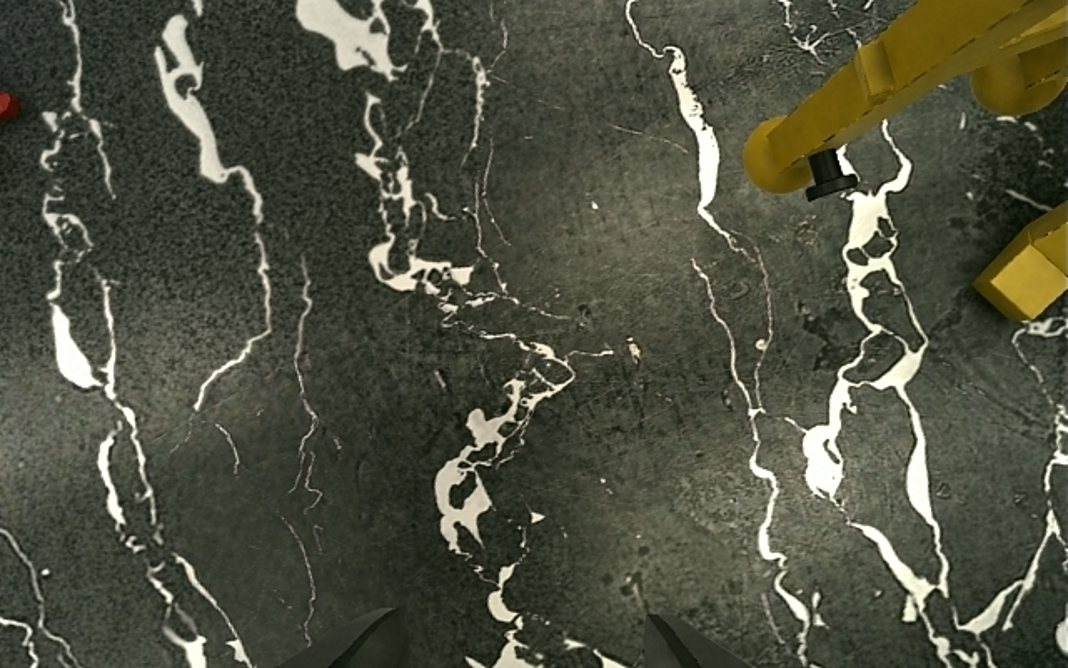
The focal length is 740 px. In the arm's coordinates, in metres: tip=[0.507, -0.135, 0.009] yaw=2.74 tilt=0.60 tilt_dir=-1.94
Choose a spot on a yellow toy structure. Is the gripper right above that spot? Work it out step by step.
Yellow toy structure: at (987, 32)
Spot straight below the gripper: (532, 486)
Error right in the picture ≈ 0.062 m
Error up in the picture ≈ 0.082 m
Picture right, in the arm's axes = (cos(yaw), sin(yaw)) = (cos(2.74), sin(2.74)) = (-0.920, 0.391)
Picture up, in the arm's axes = (-sin(yaw), cos(yaw)) = (-0.391, -0.920)
Move = error right × picture right + error up × picture up = 0.062 × (-0.920, 0.391) + 0.082 × (-0.391, -0.920) = (-0.089, -0.051) m
New position = tip + move = (0.507, -0.135) + (-0.089, -0.051) = (0.418, -0.186) m
Length of the move = √((-0.089)² + (-0.051)²) = 0.103 m
Lined up (within 0.02 m)? 0.103 ≥ 0.02, so no
